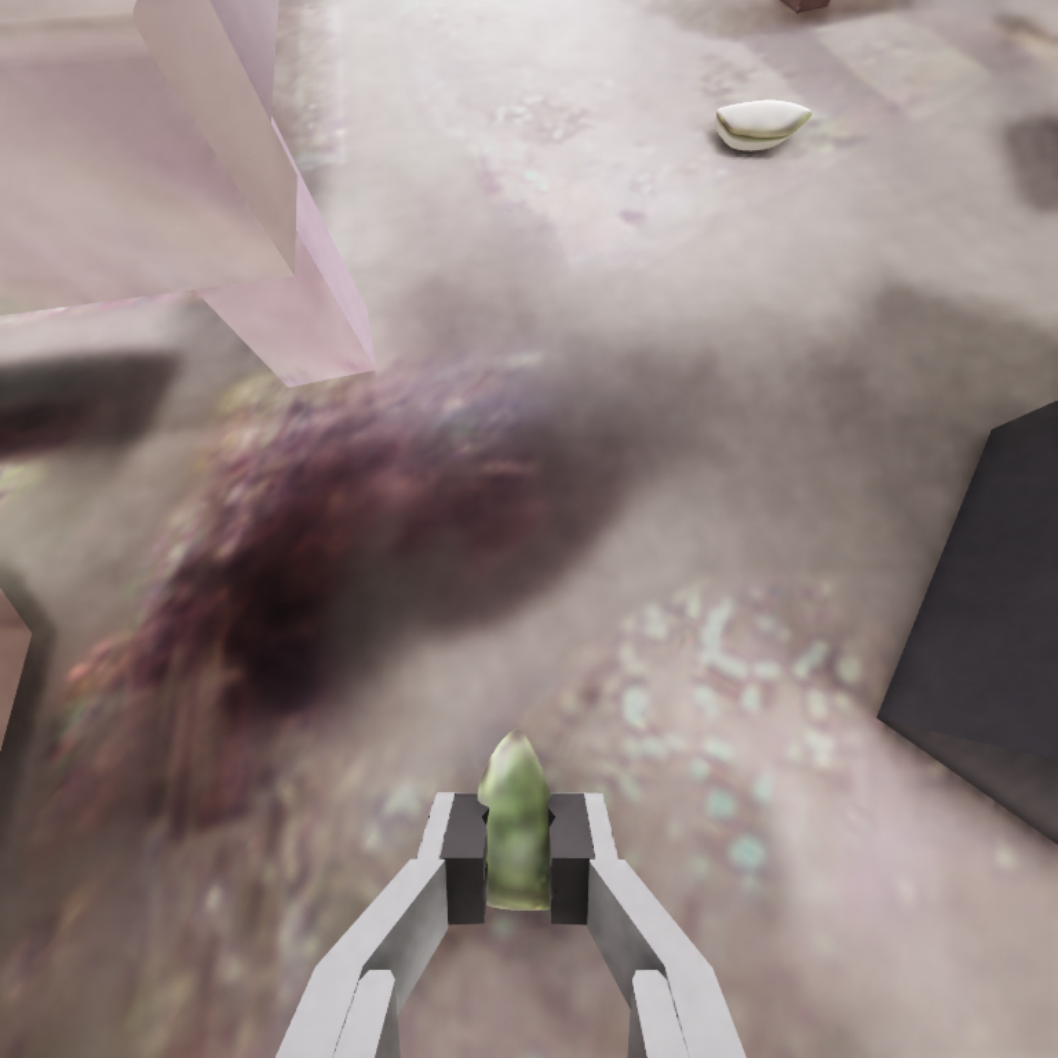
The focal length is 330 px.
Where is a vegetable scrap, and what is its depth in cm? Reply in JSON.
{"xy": [774, 120], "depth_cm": 19.6}
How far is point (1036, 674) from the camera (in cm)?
8.3
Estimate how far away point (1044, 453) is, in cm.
11.6
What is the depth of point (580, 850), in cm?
7.3
